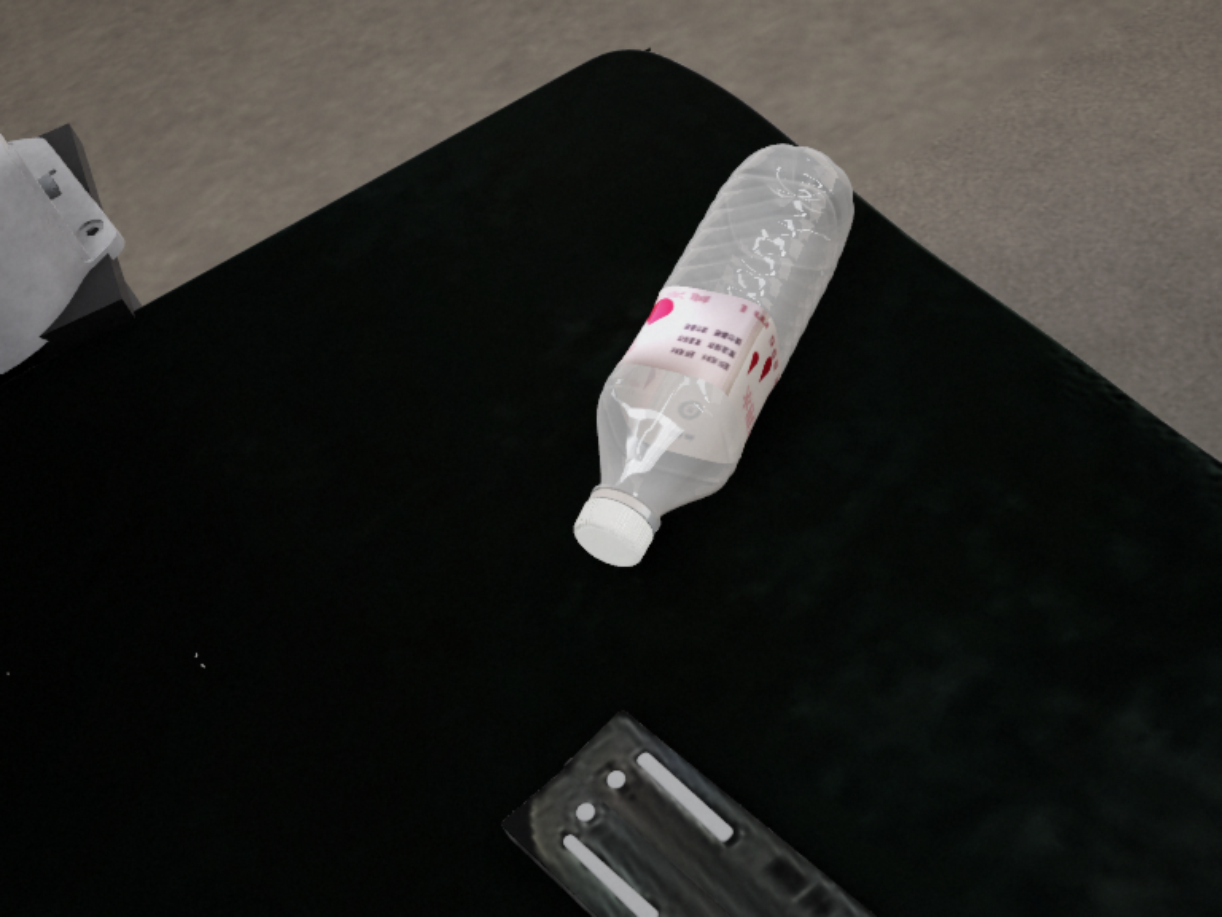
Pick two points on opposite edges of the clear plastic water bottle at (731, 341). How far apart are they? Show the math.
Real size ≈ 6.6 cm
Edges: (655, 303), (784, 367)
Size in the image = √((784 − 655)² + (367 − 303)²) = 144 px
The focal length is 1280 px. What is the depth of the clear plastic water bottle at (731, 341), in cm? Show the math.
Depth = focal length × real size / size in the image = 1280 × 6.6 / 144 = 58.7 cm
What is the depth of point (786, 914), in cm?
43.5
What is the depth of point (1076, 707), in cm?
47.4
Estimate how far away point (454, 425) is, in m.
0.626
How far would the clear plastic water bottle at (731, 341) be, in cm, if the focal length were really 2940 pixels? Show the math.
Depth = focal length × real size / size in the image = 2940 × 6.6 / 144 = 134.8 cm
